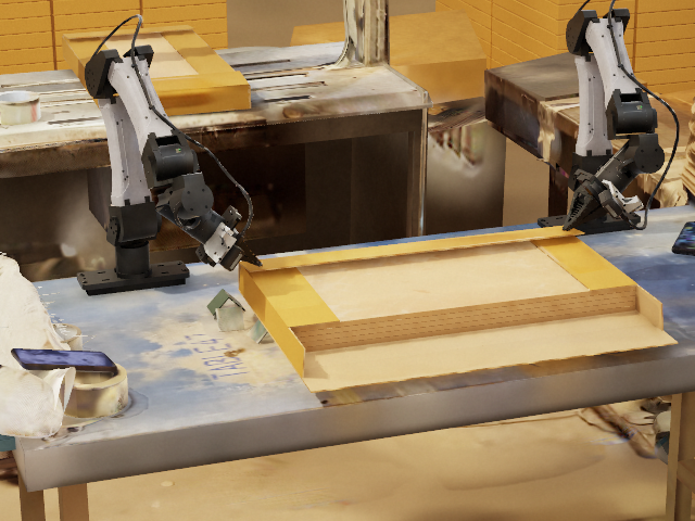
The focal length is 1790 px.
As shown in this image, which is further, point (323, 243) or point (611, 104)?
point (323, 243)

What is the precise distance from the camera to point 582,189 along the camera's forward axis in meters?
3.264

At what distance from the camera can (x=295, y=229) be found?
4204mm

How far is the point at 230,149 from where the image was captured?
3949 mm

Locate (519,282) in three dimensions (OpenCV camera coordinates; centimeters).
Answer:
(29.4, 3.8, 305.8)

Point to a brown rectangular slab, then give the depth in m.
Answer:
(388, 334), 2.931 m

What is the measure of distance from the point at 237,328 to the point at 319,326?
0.236 meters

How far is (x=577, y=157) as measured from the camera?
11.436ft

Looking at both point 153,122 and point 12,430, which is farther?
point 153,122

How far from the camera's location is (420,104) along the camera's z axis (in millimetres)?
4066

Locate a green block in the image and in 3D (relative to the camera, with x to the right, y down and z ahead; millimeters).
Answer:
(228, 322), at (-205, 107, 3077)

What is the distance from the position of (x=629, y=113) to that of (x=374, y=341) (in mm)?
687

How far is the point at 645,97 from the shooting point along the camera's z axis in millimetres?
3259

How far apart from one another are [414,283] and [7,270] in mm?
699

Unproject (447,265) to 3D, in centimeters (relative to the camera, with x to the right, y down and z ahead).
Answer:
(17.6, 0.9, 314.0)

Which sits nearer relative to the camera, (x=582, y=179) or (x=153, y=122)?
(x=153, y=122)

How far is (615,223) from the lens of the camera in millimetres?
3532

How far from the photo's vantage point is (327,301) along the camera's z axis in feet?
9.786

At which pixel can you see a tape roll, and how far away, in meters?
(16,103), 3.826 meters

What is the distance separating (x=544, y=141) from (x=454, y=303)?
1.419 meters
